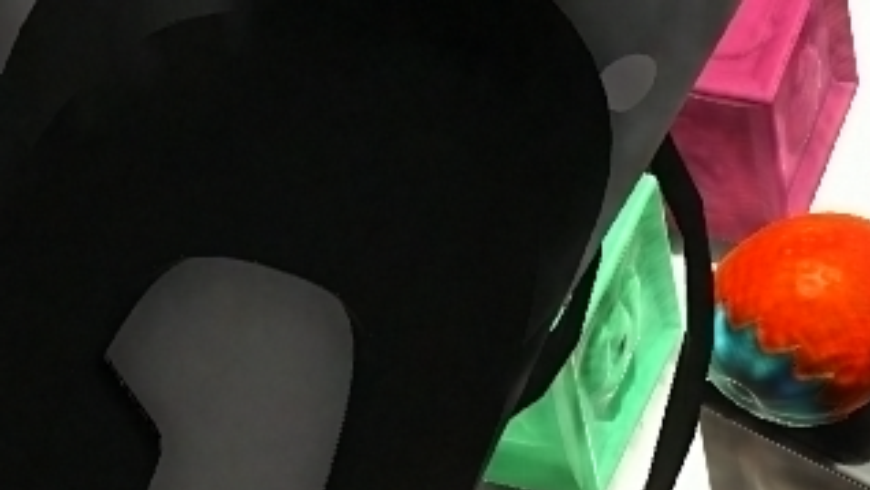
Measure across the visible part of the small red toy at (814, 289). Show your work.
Actual span ≈ 4.4 cm
Endpoints: (807, 426), (819, 213)
Span in pixels = √((819 - 807)² + (426 - 213)²) = 213 px
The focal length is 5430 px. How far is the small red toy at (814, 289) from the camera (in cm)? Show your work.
Depth = focal length · actual span / span in pixels = 5430 · 4.4 / 213 = 112.2 cm
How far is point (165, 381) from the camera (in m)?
0.560
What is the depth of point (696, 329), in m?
0.843
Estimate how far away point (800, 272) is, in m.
1.118
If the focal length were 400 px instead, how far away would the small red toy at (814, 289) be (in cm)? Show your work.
Depth = focal length · actual span / span in pixels = 400 · 4.4 / 213 = 8.3 cm
